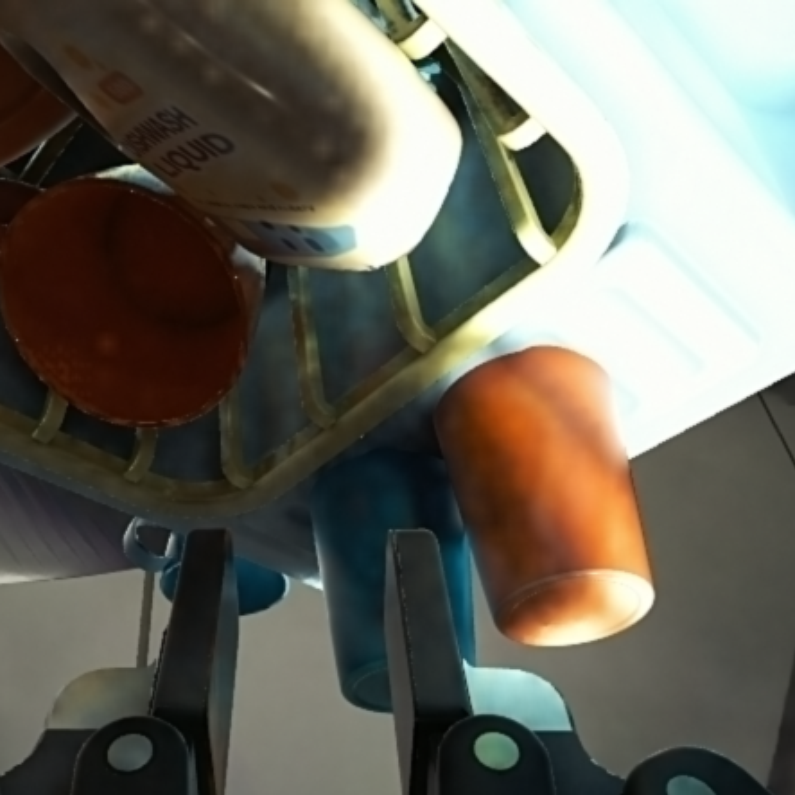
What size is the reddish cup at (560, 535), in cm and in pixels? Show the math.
Actual size ~ 6.1 cm
Opposite edges: (508, 353), (590, 640)
Size in the image = sqrt((590 - 508)**2 + (640 - 353)**2) = 298 px
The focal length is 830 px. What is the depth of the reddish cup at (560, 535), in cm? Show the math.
Depth = focal length * actual size / size in the image = 830 * 6.1 / 298 = 17.0 cm
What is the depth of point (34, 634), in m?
0.808
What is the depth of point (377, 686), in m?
0.187
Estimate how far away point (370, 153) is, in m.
0.122
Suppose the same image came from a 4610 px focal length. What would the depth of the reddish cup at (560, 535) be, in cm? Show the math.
Depth = focal length * actual size / size in the image = 4610 * 6.1 / 298 = 94.4 cm
